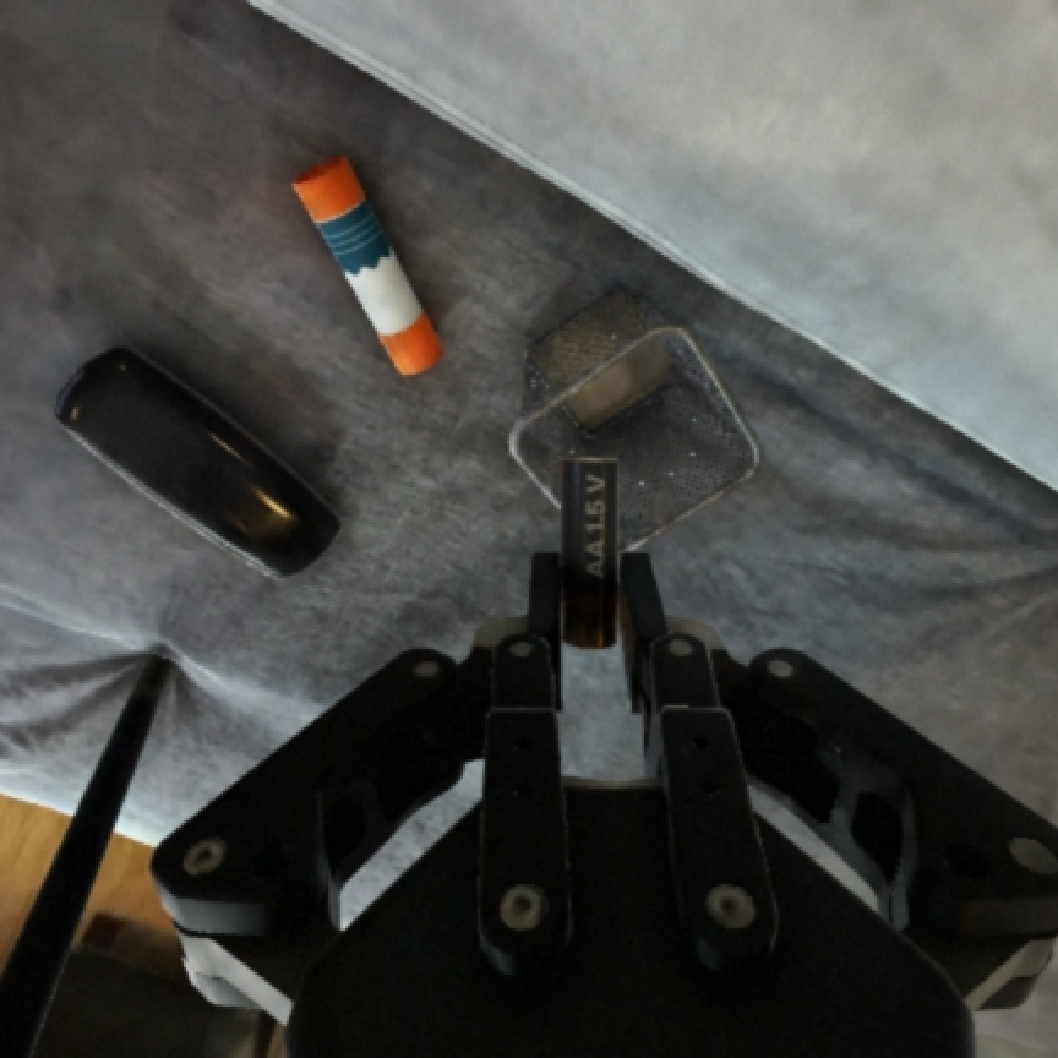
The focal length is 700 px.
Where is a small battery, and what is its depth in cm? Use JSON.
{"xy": [579, 493], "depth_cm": 17.0}
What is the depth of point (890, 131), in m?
0.189
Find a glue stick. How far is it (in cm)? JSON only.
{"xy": [395, 304], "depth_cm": 35.4}
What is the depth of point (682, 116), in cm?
19.8
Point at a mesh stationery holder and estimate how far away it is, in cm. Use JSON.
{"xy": [606, 385], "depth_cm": 42.2}
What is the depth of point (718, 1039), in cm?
7.9
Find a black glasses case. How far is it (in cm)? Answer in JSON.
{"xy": [295, 530], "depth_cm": 41.9}
